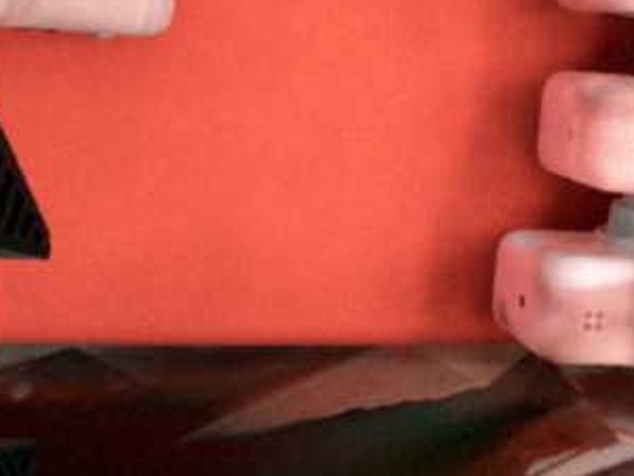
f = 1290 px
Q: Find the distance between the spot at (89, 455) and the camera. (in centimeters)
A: 31.3 centimeters from the camera.
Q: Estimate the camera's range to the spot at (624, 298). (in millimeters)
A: Roughly 319 millimeters.
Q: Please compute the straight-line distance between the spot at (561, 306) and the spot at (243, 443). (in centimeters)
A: Best guess: 8.6 centimeters.
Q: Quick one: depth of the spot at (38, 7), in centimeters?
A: It's roughly 28.3 centimeters from the lens.
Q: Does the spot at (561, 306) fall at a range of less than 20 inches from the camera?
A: yes
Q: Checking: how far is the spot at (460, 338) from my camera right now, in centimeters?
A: Roughly 37.2 centimeters from the viewpoint.
